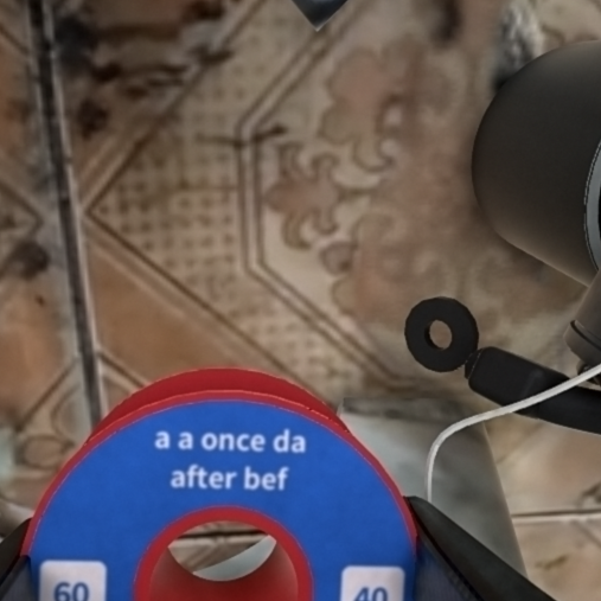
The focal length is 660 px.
Are the camera and pixel (460,492) separated by more than 30 cm? Write 1 for yes and 0 for no.
=> 0
Let me check the distance from pixel (398,503) to pixel (460,492). Measure in centimeters. Just the number.
=> 15.5
Depth of the silver solder wire at (454,428) from the viewer, in centimeters? Just the number.
=> 10.8
how far is the dark sleeve at (544,161) from the silver solder wire at (454,428) in real life
Measure in centimeters. Just the number.
=> 11.5
How far does the dark sleeve at (544,161) lie from the point of view of this shot, in centimeters? Just the number.
=> 19.5
Pixel (398,503) and pixel (451,441): which of them is farther from the lens?
=> pixel (451,441)
Give the depth of pixel (576,235) relative to the camera. Measure in centimeters. Just the number.
=> 18.2
